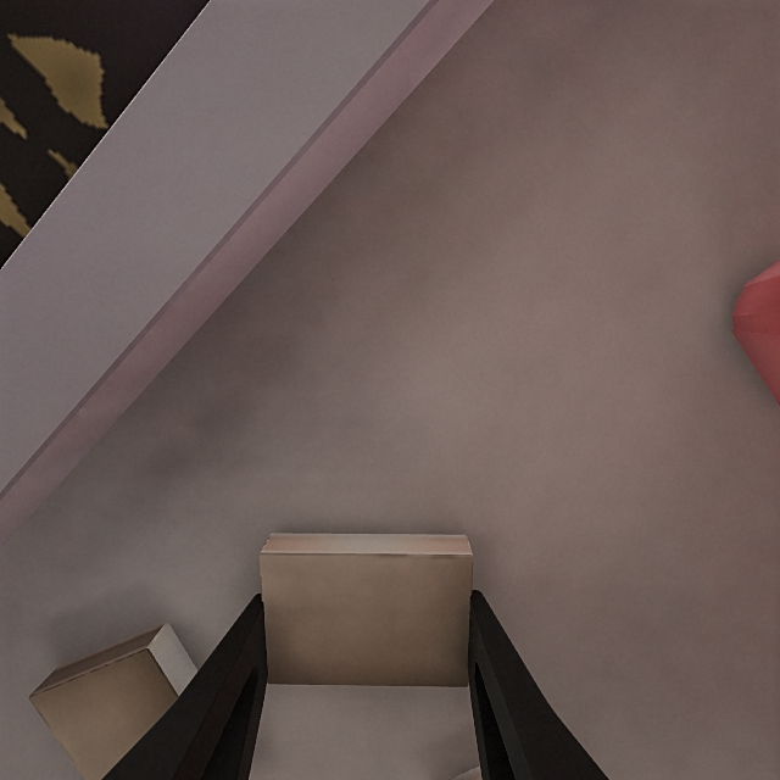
The true width of the beige tile at x=329, y=631 is 5.1 cm.
The beige tile at x=329, y=631 appears at a camera distance of 10.4 cm.
